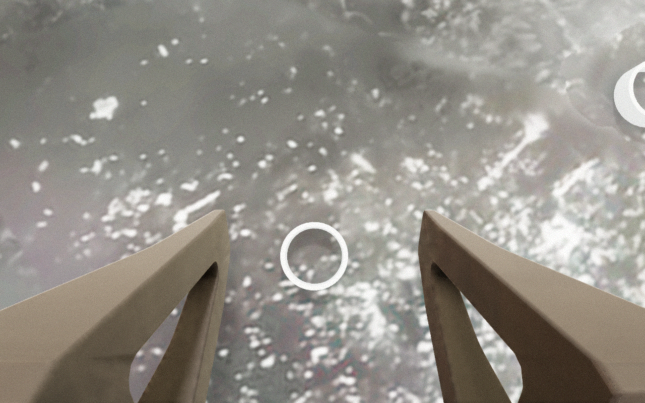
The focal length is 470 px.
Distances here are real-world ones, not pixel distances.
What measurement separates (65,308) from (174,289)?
23mm

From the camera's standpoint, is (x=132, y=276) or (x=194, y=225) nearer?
(x=132, y=276)

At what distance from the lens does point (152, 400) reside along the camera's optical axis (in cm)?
9.8

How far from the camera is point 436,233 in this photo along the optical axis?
0.11 m

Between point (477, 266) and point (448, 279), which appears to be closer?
point (477, 266)

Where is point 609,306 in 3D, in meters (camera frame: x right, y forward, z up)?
(0.039, 0.064, -0.014)

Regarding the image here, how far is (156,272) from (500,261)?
5.9 cm

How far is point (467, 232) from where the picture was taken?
0.10m

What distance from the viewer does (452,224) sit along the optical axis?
0.11 meters

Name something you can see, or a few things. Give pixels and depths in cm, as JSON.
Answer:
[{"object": "pale ring", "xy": [338, 276], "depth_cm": 14.0}]

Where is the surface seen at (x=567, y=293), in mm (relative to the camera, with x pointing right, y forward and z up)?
(36, 69, -13)

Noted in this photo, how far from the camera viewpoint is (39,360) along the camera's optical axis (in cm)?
5.1

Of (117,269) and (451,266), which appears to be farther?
(451,266)

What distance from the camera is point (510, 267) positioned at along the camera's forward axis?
0.260 feet

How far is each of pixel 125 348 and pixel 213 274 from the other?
0.05m

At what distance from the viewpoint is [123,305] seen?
2.58 inches

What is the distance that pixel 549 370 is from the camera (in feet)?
0.20

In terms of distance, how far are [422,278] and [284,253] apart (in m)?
0.04
